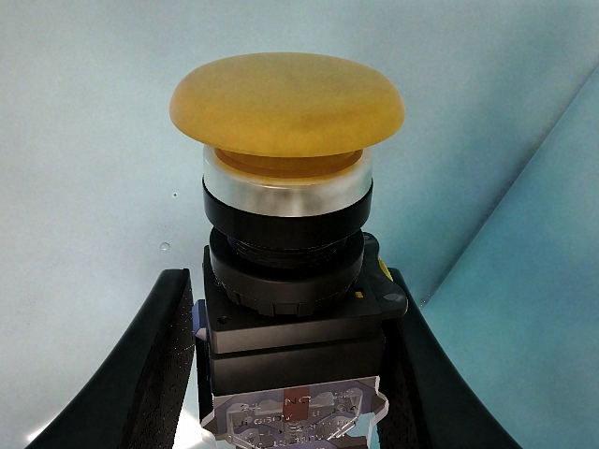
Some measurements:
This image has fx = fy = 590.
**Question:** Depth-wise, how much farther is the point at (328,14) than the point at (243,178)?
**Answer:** 88 millimetres.

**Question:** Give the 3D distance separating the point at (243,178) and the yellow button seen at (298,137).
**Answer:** 13 millimetres.

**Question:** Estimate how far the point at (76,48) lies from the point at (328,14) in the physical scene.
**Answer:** 73 millimetres.

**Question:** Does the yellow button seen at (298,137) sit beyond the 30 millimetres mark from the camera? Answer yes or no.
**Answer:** Yes.

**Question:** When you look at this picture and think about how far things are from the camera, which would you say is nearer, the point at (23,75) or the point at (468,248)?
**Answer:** The point at (23,75).

